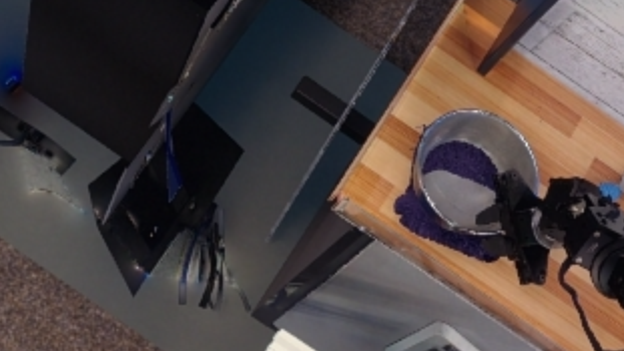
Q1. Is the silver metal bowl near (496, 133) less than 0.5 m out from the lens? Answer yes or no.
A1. no

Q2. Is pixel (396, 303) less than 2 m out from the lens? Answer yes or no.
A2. yes

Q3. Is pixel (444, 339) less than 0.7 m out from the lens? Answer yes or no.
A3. no

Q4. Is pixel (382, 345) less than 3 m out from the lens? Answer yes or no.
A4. yes

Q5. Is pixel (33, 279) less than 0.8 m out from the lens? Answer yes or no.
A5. no

